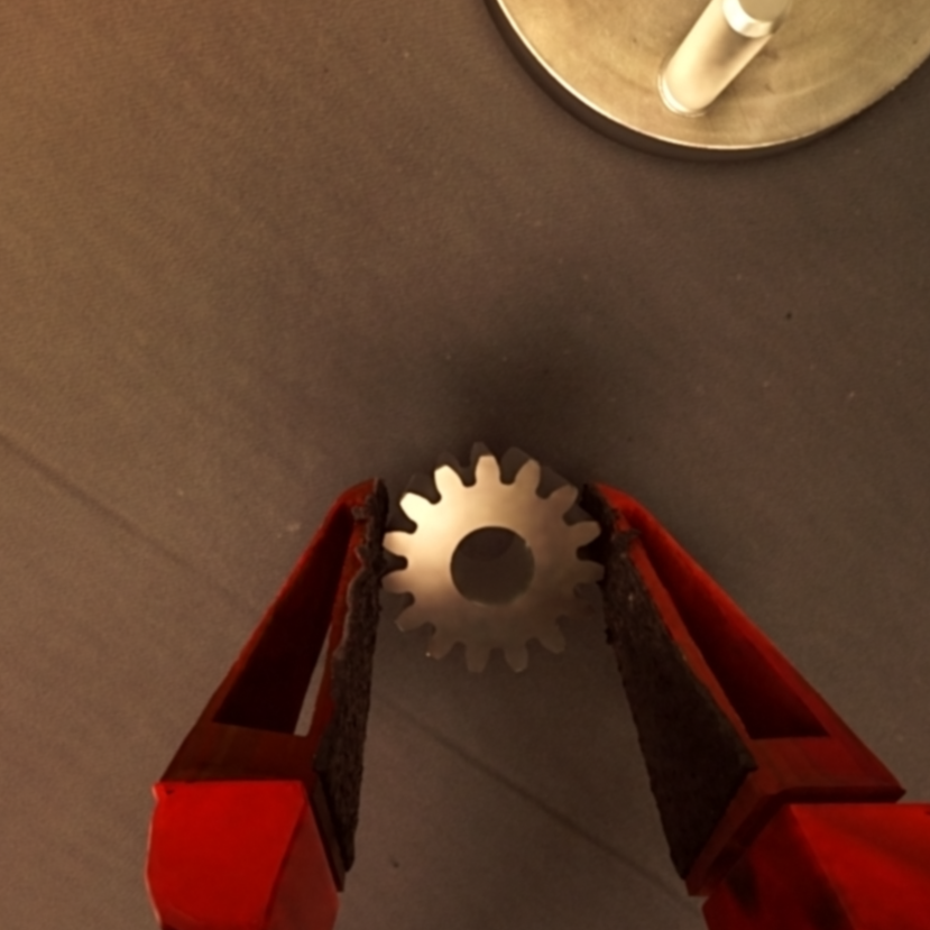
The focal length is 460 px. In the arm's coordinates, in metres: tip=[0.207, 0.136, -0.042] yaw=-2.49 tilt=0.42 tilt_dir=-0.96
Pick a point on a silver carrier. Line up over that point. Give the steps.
Silver carrier: at (660, 1)
Where the gripper would land: (475, 481)
Gap right in the image ~ 0.044 m
Gap up in the image ~ 0.122 m
Image right, in the arm's axes = (cos(yaw), sin(yaw)) = (cos(-2.49), sin(-2.49)) = (-0.795, -0.606)
Image up, in the arm's axes = (-sin(yaw), cos(yaw)) = (0.606, -0.795)
Move = gap right * image right + gap up * image up = 0.044 * (-0.795, -0.606) + 0.122 * (0.606, -0.795) = (0.039, -0.124) m
New position = tip + move = (0.207, 0.136) + (0.039, -0.124) = (0.246, 0.012) m
Distance to move = sqrt(0.039**2 + (-0.124)**2) = 0.130 m
Lined up before the move (within 0.02 m)? 0.130 >= 0.02, so no
